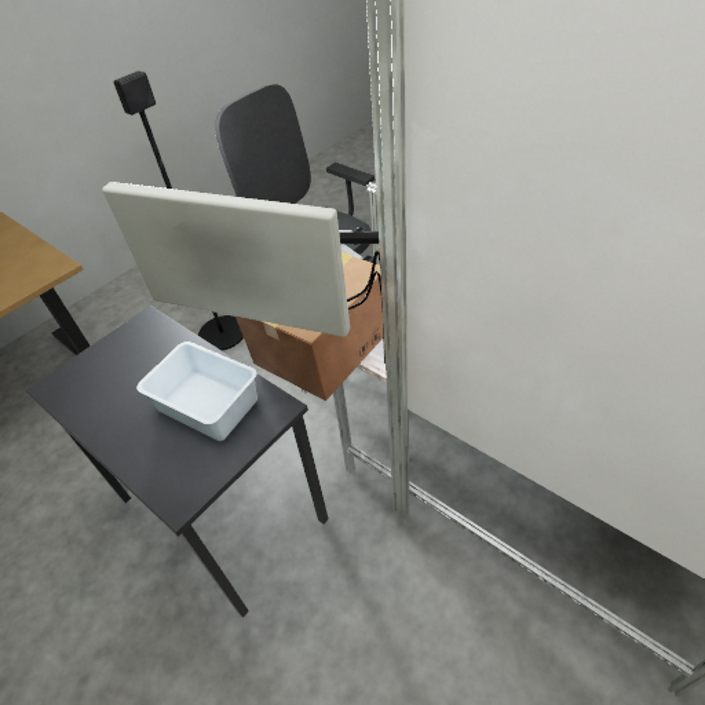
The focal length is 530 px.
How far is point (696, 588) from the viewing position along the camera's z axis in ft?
6.071

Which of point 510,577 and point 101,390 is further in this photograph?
point 510,577

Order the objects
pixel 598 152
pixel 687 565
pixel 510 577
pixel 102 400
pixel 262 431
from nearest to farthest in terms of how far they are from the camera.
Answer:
pixel 598 152 → pixel 687 565 → pixel 262 431 → pixel 102 400 → pixel 510 577

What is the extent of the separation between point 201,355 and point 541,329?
1.022 m

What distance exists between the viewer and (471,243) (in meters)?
1.052

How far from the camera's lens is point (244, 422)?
157.1cm

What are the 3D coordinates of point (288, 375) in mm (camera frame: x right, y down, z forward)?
(-191, 68, 1587)

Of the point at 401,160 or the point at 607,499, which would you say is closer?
the point at 401,160

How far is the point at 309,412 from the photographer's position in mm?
2511

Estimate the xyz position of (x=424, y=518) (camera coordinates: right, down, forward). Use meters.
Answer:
(0.286, 0.657, 2.105)

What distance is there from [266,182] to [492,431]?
1.725 m

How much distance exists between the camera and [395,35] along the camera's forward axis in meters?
0.859

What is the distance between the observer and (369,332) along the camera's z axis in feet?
5.288

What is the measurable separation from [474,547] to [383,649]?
49.3 centimetres

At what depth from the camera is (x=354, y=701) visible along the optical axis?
170.3 cm

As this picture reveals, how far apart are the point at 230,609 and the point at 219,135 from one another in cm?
190.3

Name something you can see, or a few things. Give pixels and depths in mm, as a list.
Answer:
- stand lamp [135, 88]: 1964 mm
- tub [212, 400]: 1632 mm

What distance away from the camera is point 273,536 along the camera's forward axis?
6.905ft
